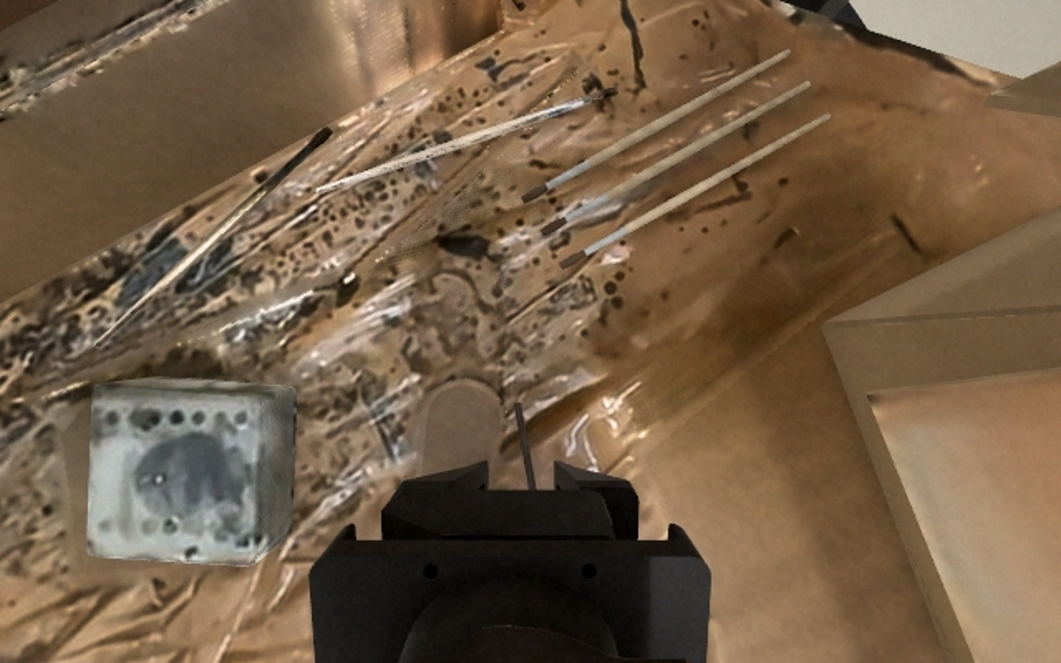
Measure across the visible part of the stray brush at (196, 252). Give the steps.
Physical size ≈ 18.0 cm
Opposite edges: (96, 347), (329, 129)
Apparent size = √((329 - 96)² + (347 - 129)²) = 319 px
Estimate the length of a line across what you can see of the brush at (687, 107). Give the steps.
Physical size ≈ 17.8 cm
Opposite edges: (522, 200), (790, 50)
Apparent size = √((790 - 522)² + (200 - 50)²) = 307 px
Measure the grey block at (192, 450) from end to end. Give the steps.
Physical size ≈ 8.7 cm
Opposite edges: (188, 563), (195, 379)
Apparent size = √((195 - 188)² + (563 - 379)²) = 184 px
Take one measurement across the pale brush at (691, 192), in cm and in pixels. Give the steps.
Physical size ≈ 17.8 cm
Opposite edges: (560, 266), (830, 114)
Apparent size = √((830 - 560)² + (266 - 114)²) = 310 px
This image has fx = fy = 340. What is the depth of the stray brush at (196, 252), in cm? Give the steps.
Distance = focal length · physical size / apparent size = 340 · 18.0 / 319 = 19.2 cm
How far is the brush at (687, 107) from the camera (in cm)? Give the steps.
Distance = focal length · physical size / apparent size = 340 · 17.8 / 307 = 19.7 cm
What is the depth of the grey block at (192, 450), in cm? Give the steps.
Distance = focal length · physical size / apparent size = 340 · 8.7 / 184 = 16.1 cm
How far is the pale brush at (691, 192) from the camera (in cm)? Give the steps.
Distance = focal length · physical size / apparent size = 340 · 17.8 / 310 = 19.5 cm
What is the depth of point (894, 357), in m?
0.159
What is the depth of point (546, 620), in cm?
7.4
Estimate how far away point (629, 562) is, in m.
0.086
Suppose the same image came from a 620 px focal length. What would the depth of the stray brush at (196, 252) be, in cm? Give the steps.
Distance = focal length · physical size / apparent size = 620 · 18.0 / 319 = 35.0 cm
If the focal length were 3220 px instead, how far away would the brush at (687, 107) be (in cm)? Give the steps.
Distance = focal length · physical size / apparent size = 3220 · 17.8 / 307 = 186.7 cm
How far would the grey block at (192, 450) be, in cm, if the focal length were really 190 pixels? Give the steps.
Distance = focal length · physical size / apparent size = 190 · 8.7 / 184 = 9.0 cm
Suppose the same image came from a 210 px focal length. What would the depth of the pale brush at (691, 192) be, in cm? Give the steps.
Distance = focal length · physical size / apparent size = 210 · 17.8 / 310 = 12.1 cm
